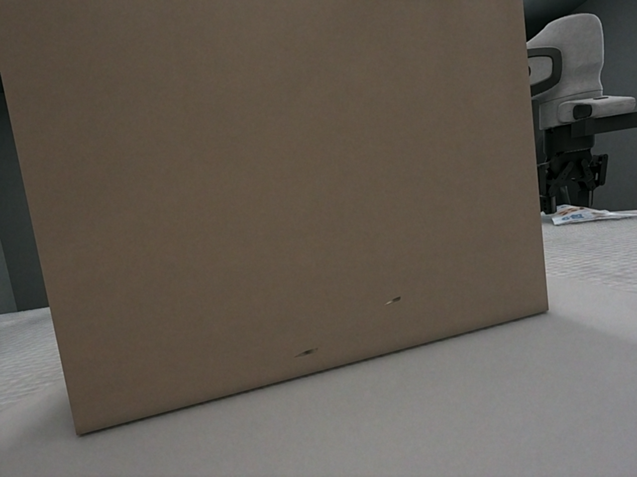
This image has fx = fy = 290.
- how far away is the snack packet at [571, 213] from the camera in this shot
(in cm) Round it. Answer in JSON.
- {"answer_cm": 53}
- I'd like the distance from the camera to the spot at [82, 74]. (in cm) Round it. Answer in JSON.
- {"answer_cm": 13}
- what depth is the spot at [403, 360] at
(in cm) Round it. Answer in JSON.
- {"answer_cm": 15}
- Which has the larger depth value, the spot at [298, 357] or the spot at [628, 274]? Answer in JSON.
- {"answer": "spot at [628, 274]"}
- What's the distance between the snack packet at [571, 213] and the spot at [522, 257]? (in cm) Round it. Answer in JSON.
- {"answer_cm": 49}
